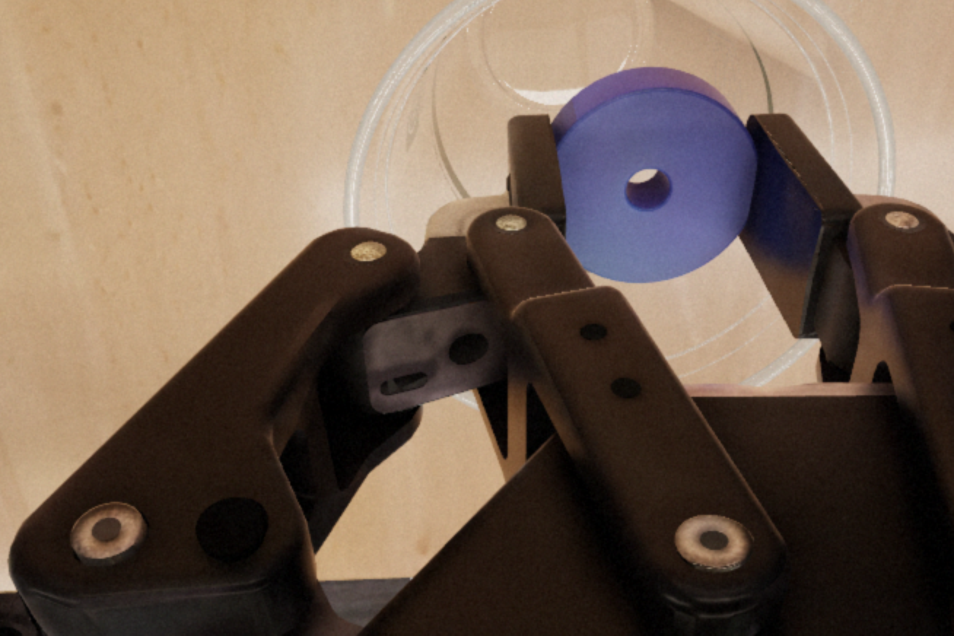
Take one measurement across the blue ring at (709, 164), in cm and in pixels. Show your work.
True span ≈ 3.8 cm
Edge pixels: (644, 67), (672, 278)
Span in the image = √((672 − 644)² + (278 − 67)²) = 213 px
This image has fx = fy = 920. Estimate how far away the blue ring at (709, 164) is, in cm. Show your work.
Distance from the camera = focal length × true span / span in the image = 920 × 3.8 / 213 = 16.4 cm
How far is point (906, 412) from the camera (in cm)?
8.6
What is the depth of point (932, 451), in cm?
7.8
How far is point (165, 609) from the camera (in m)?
0.069
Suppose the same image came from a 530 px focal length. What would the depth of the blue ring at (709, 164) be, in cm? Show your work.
Distance from the camera = focal length × true span / span in the image = 530 × 3.8 / 213 = 9.5 cm
